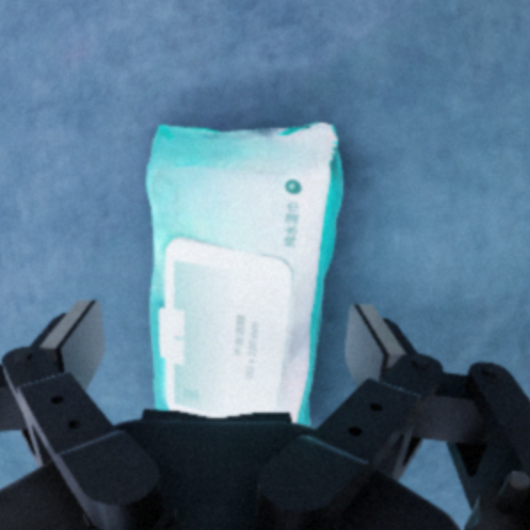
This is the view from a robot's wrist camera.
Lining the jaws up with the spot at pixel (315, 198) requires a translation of 4 cm to the right and 4 cm up.
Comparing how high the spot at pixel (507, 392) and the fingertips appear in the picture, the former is lower.
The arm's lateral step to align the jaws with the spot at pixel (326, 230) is 4 cm to the right.
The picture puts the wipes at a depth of 19 cm.
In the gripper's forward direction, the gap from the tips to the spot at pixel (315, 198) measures 4 cm.
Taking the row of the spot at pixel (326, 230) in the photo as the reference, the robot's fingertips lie below it.
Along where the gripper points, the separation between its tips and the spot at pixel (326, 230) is 4 cm.
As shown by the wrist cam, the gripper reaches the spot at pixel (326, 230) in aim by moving up.
